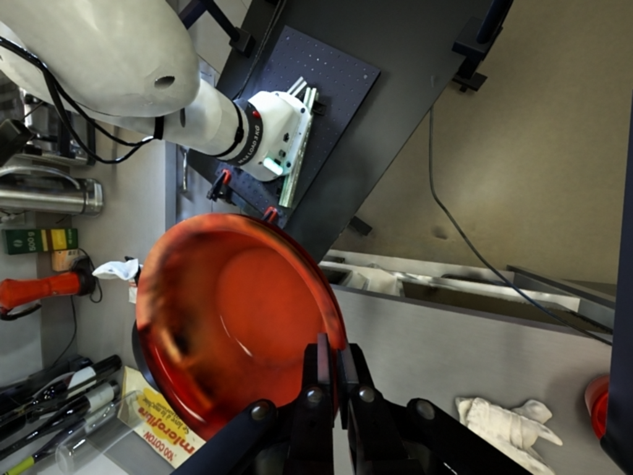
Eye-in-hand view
Estimate the camera's range to the green coffee package at [25, 245]. [inches]

31.6 inches

Relative to the camera, is the dark wine bottle at [110, 366] farther off than the steel kettle at [44, 187]?

yes

What's the depth to the point at [39, 38] (inches)?

6.3 inches

Distance of the dark wine bottle at [110, 366] relative to the green coffee package at [25, 245] (inches)?

23.3 inches

Say how far the point at [163, 57] is from the steel kettle at [44, 187]. [inches]

38.6 inches

